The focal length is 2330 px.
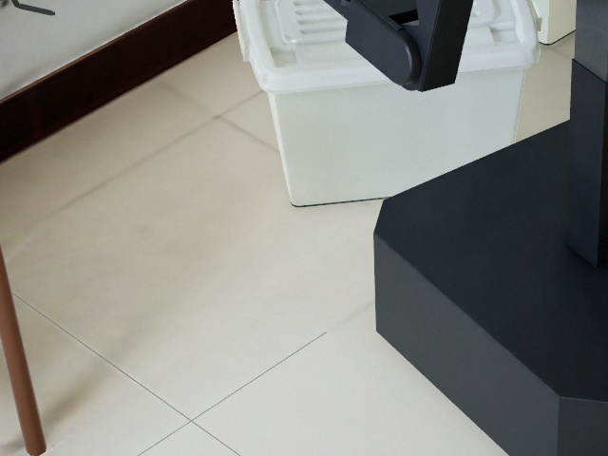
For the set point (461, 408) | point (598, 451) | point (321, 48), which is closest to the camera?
point (598, 451)

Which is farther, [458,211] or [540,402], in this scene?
[458,211]

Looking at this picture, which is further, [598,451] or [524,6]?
[524,6]

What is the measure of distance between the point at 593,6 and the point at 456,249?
50.4 centimetres

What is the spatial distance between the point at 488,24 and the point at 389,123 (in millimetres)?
247

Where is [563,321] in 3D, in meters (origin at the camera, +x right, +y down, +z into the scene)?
(0.395, 0.142, 3.543)

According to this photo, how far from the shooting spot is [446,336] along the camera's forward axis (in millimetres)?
3649

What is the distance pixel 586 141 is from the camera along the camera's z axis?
3528mm

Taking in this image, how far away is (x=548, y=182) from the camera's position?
3820mm

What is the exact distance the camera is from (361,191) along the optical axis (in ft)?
13.708

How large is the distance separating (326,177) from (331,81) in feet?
0.756

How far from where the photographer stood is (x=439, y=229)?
373.4 cm

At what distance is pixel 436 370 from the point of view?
372.5 centimetres

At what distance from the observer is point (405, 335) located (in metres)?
3.775

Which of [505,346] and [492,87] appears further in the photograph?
[492,87]

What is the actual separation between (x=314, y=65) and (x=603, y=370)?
33.11 inches

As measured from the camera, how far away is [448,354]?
3.666m

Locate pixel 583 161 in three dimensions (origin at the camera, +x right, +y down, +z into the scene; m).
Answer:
(0.427, -0.102, 3.556)

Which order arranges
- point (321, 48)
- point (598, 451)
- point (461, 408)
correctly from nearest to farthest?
point (598, 451) → point (461, 408) → point (321, 48)

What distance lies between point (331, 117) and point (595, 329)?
74.8 centimetres

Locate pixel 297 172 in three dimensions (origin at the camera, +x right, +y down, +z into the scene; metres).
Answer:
(-0.011, -0.099, 4.133)

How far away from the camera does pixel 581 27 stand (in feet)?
11.247

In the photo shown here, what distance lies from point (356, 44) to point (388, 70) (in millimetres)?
82
